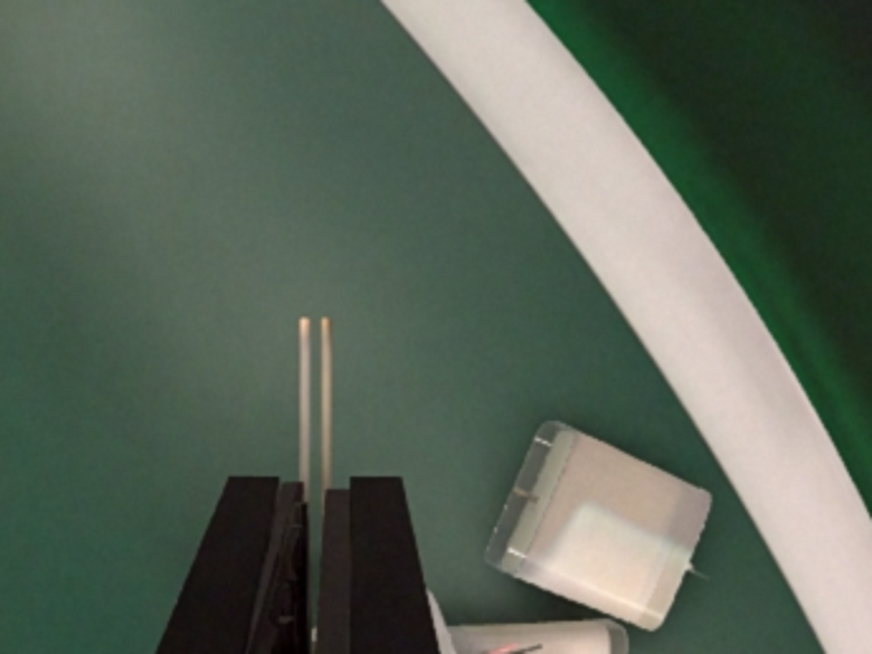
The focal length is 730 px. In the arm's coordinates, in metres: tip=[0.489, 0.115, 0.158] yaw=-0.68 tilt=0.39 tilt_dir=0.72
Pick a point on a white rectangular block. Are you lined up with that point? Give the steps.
White rectangular block: pixel (599, 505)
Spot straight below the gripper: (306, 505)
Offset right in the picture ≈ 0.075 m
Offset up in the picture ≈ 0.000 m
Picture right, in the arm's axes = (cos(yaw), sin(yaw)) = (cos(-0.68), sin(-0.68)) = (0.778, -0.629)
Picture up, in the arm's axes = (-sin(yaw), cos(yaw)) = (0.629, 0.778)
Move = offset right × picture right + offset up × picture up = 0.075 × (0.778, -0.629) + 0.000 × (0.629, 0.778) = (0.058, -0.047) m
Target = tip + move = (0.489, 0.115) + (0.058, -0.047) = (0.547, 0.068) m
Distance to move = √(0.058² + (-0.047)²) = 0.075 m
Lined up (within 0.02 m)? 0.075 ≥ 0.02, so no
